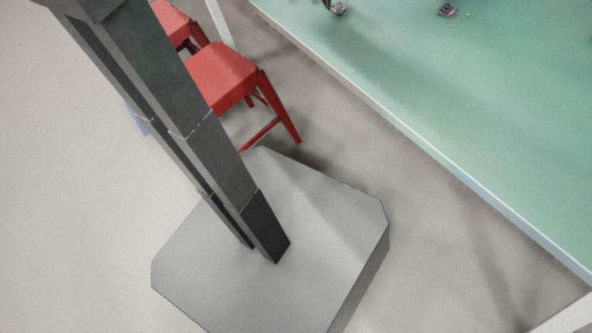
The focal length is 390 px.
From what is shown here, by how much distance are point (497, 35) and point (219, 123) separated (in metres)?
0.609

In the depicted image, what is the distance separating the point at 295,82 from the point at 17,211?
1458 millimetres

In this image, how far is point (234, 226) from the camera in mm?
1087

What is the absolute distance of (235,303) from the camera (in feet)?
3.776

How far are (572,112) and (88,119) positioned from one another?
2.142 m

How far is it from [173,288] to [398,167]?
93.9 centimetres

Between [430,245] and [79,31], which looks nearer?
[79,31]

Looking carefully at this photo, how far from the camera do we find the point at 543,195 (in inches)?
24.62

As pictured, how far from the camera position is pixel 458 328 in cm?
121.5

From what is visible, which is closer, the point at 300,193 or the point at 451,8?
the point at 451,8

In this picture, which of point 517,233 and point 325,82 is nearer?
point 517,233

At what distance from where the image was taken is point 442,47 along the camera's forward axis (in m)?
0.842

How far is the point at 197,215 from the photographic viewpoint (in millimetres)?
1343

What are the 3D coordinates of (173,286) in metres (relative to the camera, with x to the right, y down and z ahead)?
(-0.380, 0.372, 1.220)

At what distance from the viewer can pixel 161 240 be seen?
5.273 ft

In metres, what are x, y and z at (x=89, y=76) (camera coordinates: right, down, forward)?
(-1.220, -0.529, 2.315)

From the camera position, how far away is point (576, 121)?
0.683 meters
